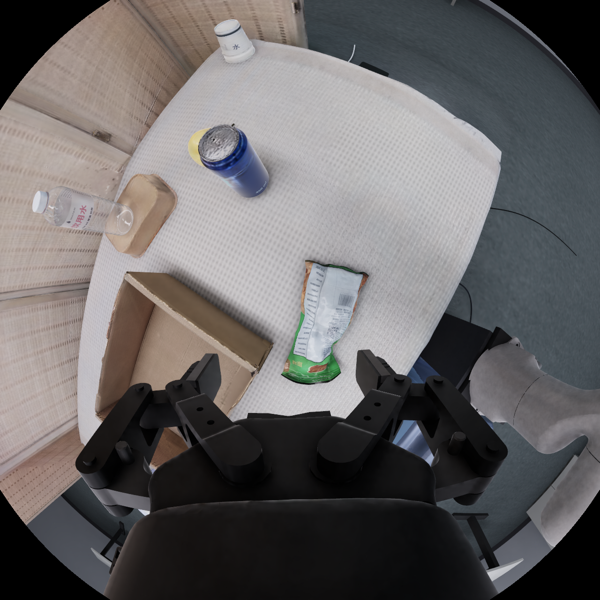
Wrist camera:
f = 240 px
[INFO] relative depth the snack packet near (325, 303) wrt the blue drink can near (219, 146): 0.126 m
[INFO] the light brown container near (150, 200) compared to the clear water bottle near (77, 217), nearer: the clear water bottle
[INFO] range to the spot at (231, 296): 0.423 m
[INFO] the spot at (394, 364) depth from viewpoint: 0.412 m
[INFO] the spot at (236, 328) z-depth: 0.392 m
